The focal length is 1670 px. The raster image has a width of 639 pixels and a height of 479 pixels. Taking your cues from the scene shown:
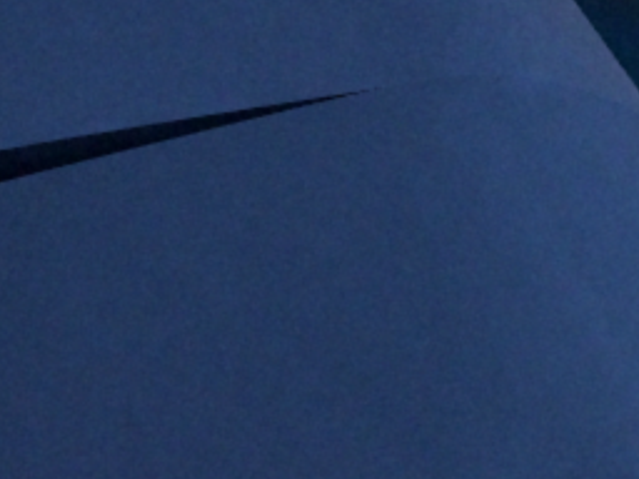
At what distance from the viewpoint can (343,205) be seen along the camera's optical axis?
0.191m

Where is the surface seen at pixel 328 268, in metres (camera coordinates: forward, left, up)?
(0.189, -0.001, -0.003)

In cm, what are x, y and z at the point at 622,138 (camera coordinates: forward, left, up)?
(21.5, -3.9, 1.3)

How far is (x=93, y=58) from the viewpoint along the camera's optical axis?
19.6 centimetres

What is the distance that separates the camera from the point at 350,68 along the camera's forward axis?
19.7 centimetres

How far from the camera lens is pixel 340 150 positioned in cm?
19.3

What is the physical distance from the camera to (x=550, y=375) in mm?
189

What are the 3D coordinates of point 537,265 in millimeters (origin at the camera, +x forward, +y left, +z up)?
(192, -25, -3)

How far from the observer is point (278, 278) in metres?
0.188

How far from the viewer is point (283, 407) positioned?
184 millimetres

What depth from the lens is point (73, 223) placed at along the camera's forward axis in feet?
0.615

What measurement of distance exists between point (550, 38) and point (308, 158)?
4.4cm

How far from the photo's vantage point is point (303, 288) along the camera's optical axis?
18.8cm
